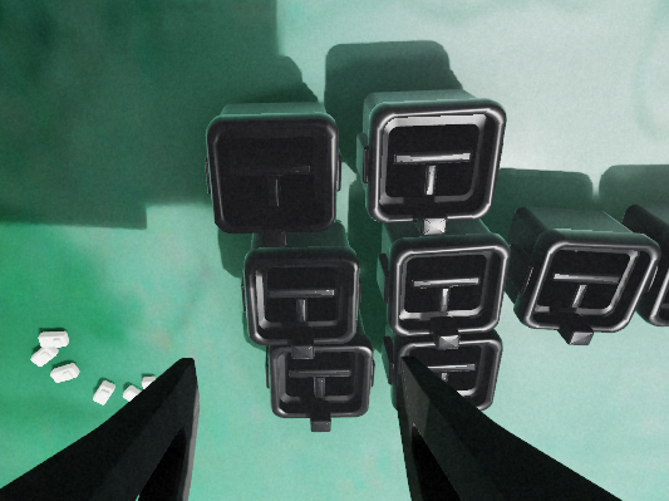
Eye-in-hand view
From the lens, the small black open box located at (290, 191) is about 134 mm away.
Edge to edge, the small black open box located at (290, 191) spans 32 mm.
